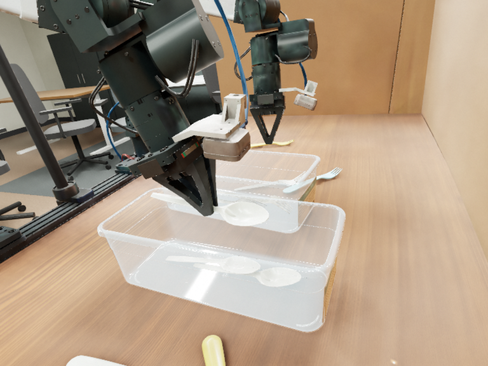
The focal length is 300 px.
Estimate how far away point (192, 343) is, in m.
0.345
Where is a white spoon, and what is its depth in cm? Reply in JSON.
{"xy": [257, 216], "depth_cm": 37.0}
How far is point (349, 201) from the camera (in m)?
0.584
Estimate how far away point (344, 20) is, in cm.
103.4
